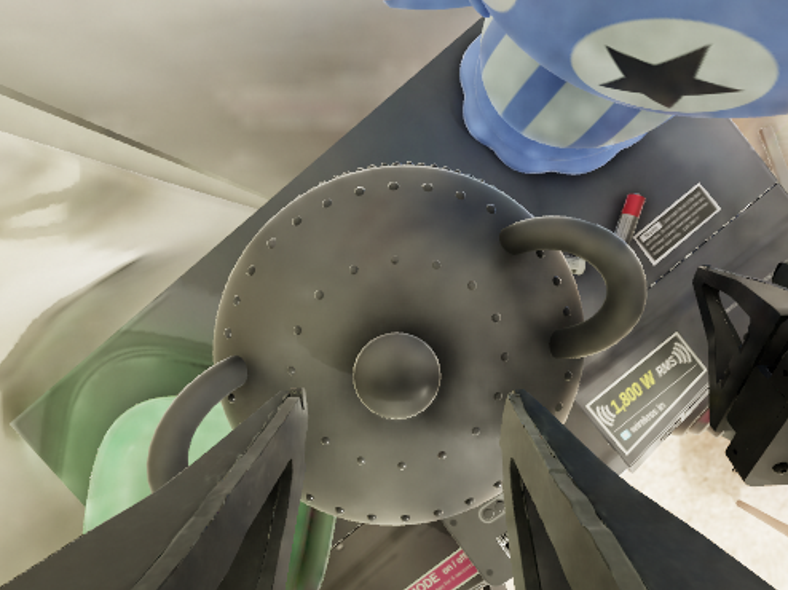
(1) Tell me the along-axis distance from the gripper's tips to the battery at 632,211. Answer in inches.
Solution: Something like 7.1 in.
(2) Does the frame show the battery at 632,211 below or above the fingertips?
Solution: The battery at 632,211 appears above the fingertips in the frame.
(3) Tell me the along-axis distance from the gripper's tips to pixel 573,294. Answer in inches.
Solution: Something like 2.0 in.
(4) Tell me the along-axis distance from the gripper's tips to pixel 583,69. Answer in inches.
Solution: Something like 1.7 in.
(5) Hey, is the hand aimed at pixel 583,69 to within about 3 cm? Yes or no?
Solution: No
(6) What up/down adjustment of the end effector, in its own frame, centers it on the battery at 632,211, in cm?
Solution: Go 2.4 cm down.
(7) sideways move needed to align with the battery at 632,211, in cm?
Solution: Roughly 13.0 cm to the right.
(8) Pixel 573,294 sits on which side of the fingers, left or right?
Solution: Right, that's it.
